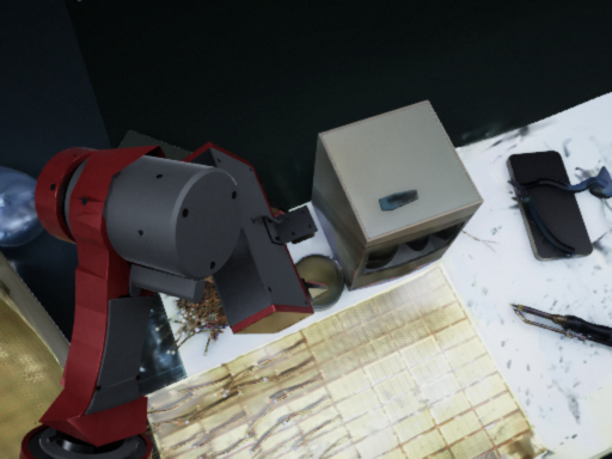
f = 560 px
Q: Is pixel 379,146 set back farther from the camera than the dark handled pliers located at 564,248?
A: no
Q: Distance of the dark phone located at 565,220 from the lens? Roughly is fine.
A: 76 cm
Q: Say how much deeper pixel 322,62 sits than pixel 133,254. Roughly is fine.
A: 58 cm
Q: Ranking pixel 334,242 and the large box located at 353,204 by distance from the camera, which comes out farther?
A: pixel 334,242
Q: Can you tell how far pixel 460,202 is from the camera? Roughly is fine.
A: 58 cm
